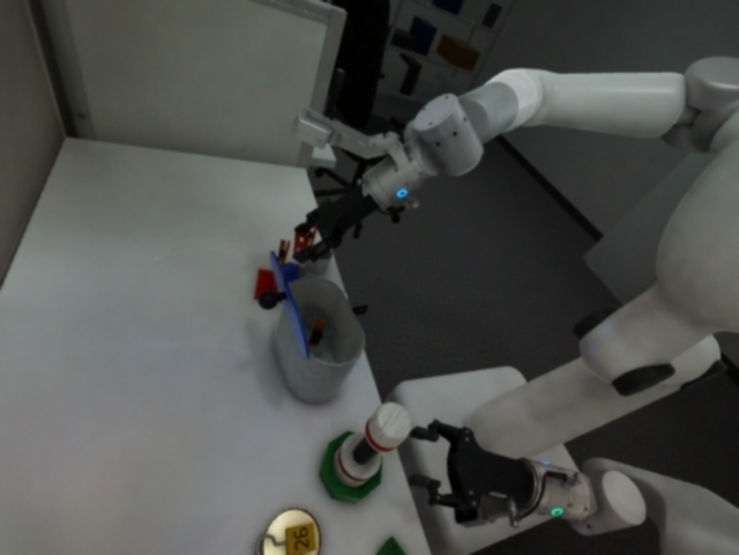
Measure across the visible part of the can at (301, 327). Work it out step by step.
True span ≈ 15.3 cm
Edge pixels: (280, 369), (328, 279)
Span in the image = √((328 − 280)² + (369 − 279)²) = 102 px
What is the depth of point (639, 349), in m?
0.633
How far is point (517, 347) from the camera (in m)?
1.850
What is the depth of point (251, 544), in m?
0.389
